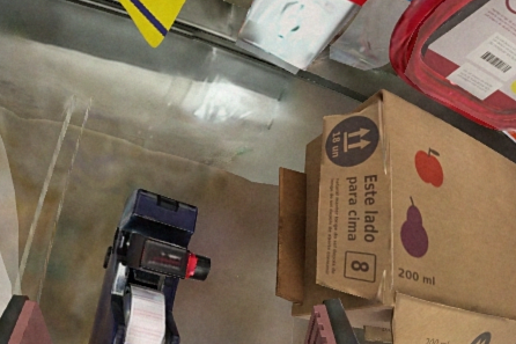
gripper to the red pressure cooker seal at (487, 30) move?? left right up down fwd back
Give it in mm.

Move the gripper 191mm to the right, 57mm up and 161mm forward.

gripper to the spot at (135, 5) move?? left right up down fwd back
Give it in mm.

Move the gripper 41mm to the left, 51mm up and 232mm forward.

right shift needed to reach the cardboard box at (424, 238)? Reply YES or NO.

YES

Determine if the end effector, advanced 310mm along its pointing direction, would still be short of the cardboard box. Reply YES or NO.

NO

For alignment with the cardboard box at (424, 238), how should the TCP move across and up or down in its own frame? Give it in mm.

To center the cardboard box at (424, 238) on the tool axis, the gripper moves 169mm to the right and 94mm down.

